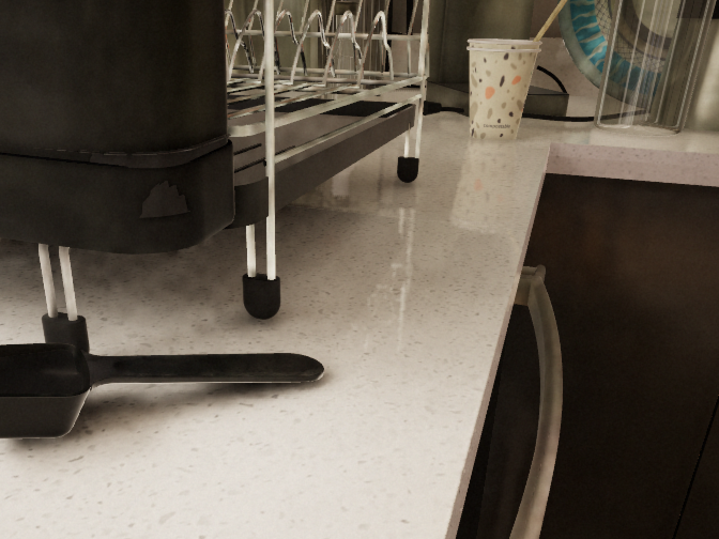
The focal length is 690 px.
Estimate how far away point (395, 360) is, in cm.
31.0
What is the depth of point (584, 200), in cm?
92.2
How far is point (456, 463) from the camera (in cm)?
24.0
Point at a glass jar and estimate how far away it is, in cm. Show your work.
Location: (661, 77)
Edges: (609, 35), (702, 55)
Size in the image = √((702 - 609)² + (55 - 35)²) = 95 px
True size ≈ 12.0 cm
Distance from the camera = focal length × true size / size in the image = 690 × 12.0 / 95 = 87.2 cm
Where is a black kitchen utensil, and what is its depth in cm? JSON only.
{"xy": [57, 386], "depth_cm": 24.7}
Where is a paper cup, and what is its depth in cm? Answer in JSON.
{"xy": [493, 67], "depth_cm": 82.2}
